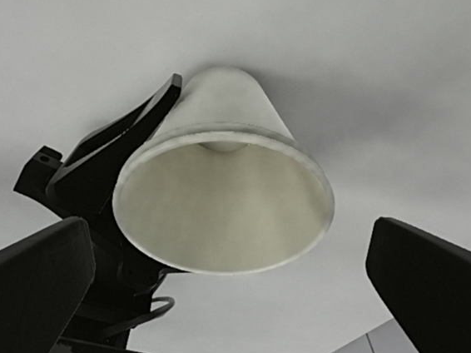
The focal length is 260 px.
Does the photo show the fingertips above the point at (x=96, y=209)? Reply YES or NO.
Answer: NO
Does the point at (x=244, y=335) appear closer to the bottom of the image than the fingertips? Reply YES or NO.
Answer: YES
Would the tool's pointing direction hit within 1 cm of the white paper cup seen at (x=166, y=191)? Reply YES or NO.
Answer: NO
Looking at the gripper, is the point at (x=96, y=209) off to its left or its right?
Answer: left
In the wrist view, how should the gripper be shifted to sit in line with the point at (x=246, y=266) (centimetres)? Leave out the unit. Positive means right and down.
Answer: (0.8, 2.8)
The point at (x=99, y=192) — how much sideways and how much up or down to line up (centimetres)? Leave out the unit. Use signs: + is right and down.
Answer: (-5.9, -0.2)
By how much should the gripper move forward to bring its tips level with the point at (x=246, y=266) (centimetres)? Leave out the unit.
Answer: 2.3
